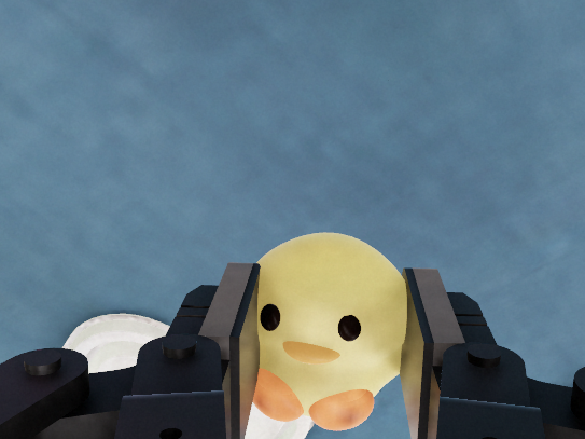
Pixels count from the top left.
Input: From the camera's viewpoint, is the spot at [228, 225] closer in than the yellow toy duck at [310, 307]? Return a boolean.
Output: false
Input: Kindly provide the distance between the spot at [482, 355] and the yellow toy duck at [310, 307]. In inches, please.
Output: 1.6
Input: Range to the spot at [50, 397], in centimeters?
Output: 10.5
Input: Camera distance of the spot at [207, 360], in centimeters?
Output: 11.4
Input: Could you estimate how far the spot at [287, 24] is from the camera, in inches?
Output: 10.2
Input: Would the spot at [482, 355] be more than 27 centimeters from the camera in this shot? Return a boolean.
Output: false
